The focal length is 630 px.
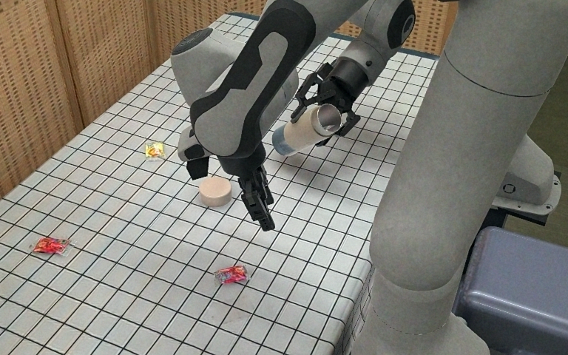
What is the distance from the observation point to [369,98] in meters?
1.528

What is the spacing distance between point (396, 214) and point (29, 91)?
4.037 feet

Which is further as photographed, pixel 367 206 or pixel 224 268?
pixel 367 206

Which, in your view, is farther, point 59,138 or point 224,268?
point 59,138

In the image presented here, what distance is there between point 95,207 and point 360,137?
1.921 ft

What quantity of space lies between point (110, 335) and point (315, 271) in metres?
0.356

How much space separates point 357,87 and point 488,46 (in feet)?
2.263

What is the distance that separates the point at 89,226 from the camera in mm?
1181

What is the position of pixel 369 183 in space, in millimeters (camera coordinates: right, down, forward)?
(174, 13, 1286)

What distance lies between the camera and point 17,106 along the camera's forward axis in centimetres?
157.3

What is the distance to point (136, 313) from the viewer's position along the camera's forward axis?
1030mm

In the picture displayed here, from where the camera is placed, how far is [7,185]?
162.2 centimetres

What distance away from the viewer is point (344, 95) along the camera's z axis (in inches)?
49.70

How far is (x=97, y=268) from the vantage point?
1.102m

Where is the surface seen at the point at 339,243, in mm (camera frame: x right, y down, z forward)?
(102, 121, 1156)

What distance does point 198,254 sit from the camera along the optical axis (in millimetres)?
1131

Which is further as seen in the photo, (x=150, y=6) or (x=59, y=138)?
(x=150, y=6)

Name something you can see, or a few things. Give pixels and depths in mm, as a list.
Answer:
- tumbler (306, 127): 1197 mm
- yellow wrapped candy (154, 150): 1348 mm
- pinkish red wrapped candy (219, 274): 1090 mm
